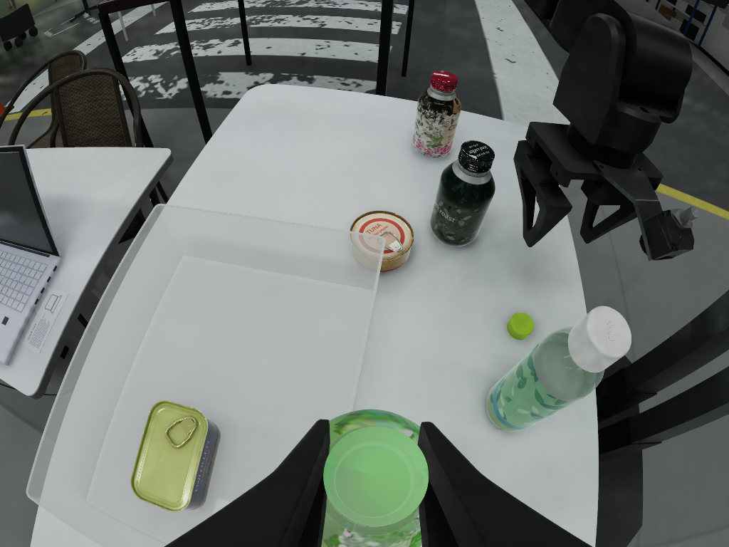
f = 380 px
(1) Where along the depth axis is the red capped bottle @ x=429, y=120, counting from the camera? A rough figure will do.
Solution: Approx. 51cm
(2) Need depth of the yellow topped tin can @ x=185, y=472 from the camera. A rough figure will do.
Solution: Approx. 27cm
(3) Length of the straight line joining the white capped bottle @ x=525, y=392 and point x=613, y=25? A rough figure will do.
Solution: Approx. 27cm
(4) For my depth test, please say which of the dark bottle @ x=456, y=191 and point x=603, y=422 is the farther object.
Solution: Point x=603, y=422
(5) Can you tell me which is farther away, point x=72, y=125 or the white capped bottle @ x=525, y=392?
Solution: Point x=72, y=125
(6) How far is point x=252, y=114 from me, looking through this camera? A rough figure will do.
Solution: Approx. 63cm
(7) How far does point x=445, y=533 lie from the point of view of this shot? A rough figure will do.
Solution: Approx. 8cm
